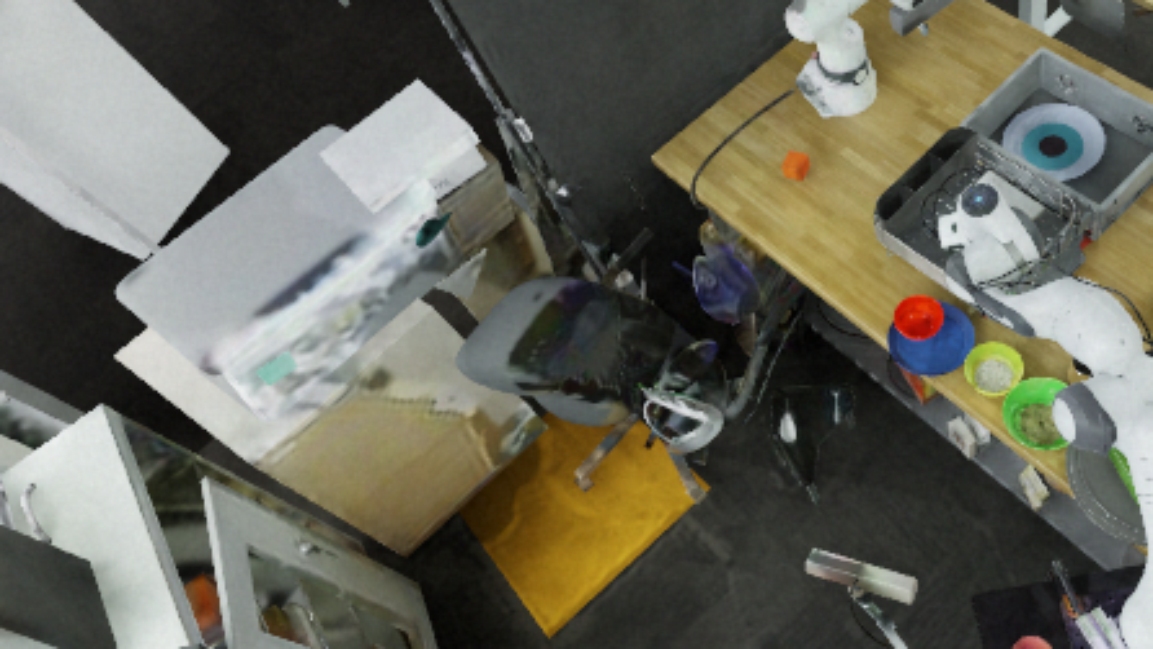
Not the length, the width: how wide is the grey plastic bin near (1131, 127), in meters? Number only.
0.40
Depth estimate for the blue plate near (955, 342), please. Report lengths in meters. Number only.
2.19
